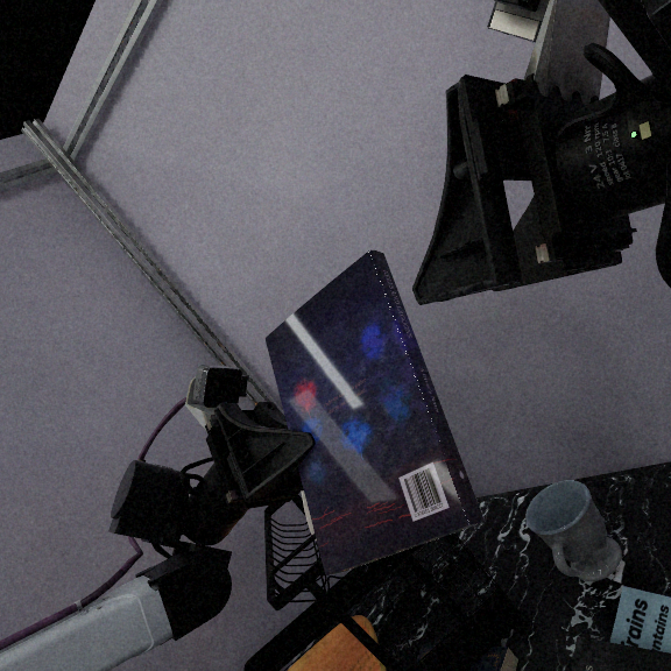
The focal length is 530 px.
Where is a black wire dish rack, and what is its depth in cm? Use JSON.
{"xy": [324, 613], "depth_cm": 87.3}
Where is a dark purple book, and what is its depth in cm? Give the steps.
Position in the image: (322, 362)
Edge pixels: (311, 298), (406, 549)
Apparent size = √((406 - 311)² + (549 - 298)²) = 268 px
True size ≈ 21.6 cm
Distance from the camera = focal length · true size / apparent size = 530 · 21.6 / 268 = 42.7 cm
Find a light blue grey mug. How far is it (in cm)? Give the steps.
Position in the image: (574, 537)
Edge pixels: (550, 546), (602, 518)
Apparent size = √((602 - 550)² + (546 - 518)²) = 59 px
True size ≈ 7.2 cm
Distance from the camera = focal length · true size / apparent size = 530 · 7.2 / 59 = 64.7 cm
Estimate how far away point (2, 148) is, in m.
0.929
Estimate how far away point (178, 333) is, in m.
1.028
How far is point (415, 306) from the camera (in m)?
0.815
